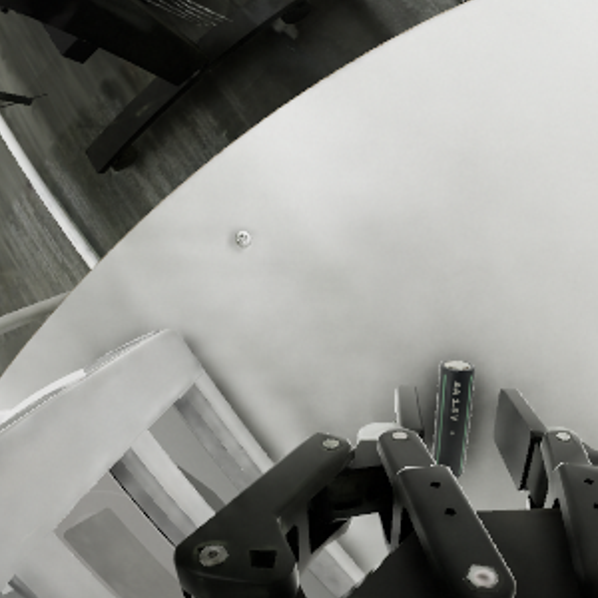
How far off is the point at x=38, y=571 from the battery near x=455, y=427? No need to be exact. 0.15 m
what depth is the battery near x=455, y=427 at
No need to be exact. 0.16 m
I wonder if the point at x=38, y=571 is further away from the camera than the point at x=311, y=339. no
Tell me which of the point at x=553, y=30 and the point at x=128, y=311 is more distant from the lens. the point at x=128, y=311
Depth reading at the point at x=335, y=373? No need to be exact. 0.18 m
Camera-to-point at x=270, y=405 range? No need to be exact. 0.19 m
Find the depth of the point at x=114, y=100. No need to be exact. 1.04 m
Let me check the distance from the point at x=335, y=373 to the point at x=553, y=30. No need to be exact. 0.17 m
